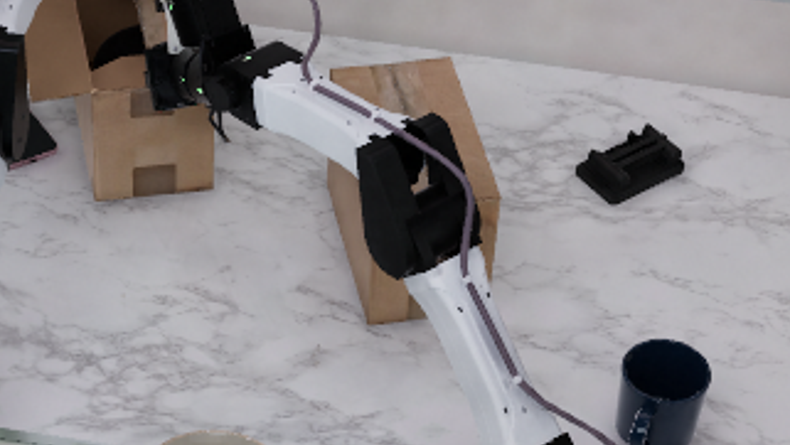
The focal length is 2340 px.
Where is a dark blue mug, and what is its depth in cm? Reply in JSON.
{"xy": [670, 401], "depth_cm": 231.5}
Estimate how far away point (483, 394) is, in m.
2.156
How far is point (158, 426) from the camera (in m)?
2.378
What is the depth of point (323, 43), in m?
2.813
